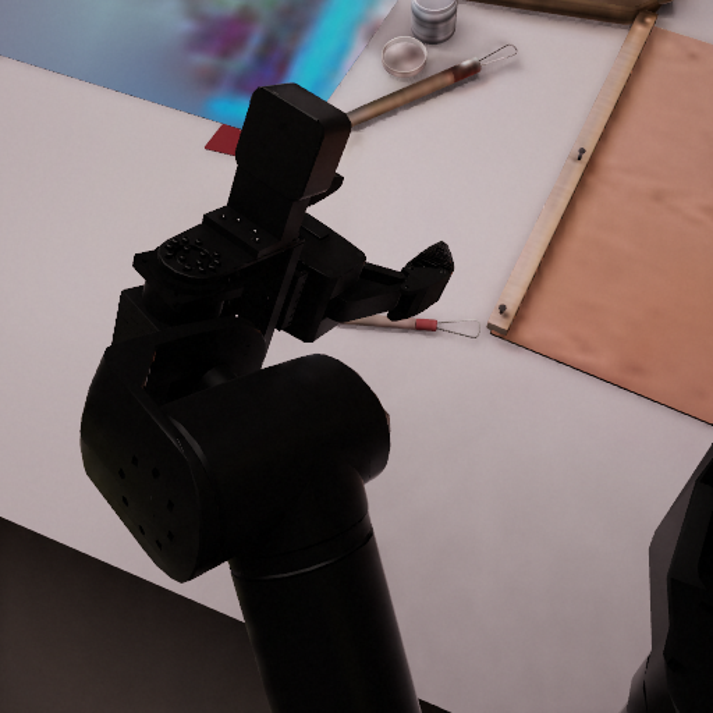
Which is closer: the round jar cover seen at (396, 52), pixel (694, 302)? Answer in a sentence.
Measured from the camera, the closer of the round jar cover seen at (396, 52) and pixel (694, 302) is pixel (694, 302).
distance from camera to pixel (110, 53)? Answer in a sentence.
The range from the camera to pixel (110, 53) is 1.024 m.
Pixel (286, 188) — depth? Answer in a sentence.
In camera coordinates, pixel (286, 188) has a depth of 0.420 m.
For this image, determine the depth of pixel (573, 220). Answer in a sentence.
The scene depth at pixel (573, 220) is 0.902 m.
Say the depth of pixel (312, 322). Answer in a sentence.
The photo places pixel (312, 322) at a depth of 0.507 m.
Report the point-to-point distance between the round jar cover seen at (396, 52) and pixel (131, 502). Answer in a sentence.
A straight line from the round jar cover seen at (396, 52) to pixel (131, 502) would be 0.790 m long.
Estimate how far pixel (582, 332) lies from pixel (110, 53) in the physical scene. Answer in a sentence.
From pixel (110, 53) to pixel (582, 332) it is 0.675 m.
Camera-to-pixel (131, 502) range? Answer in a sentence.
Seen from the camera, pixel (131, 502) lies at a depth of 0.364 m.
